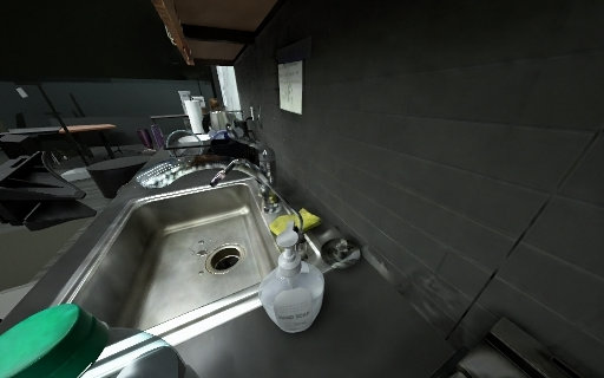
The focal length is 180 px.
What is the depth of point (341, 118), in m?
0.353
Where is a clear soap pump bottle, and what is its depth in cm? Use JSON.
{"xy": [302, 292], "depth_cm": 22.5}
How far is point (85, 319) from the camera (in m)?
0.082
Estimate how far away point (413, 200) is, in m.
0.252
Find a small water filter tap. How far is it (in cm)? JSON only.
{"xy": [301, 243], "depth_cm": 36.3}
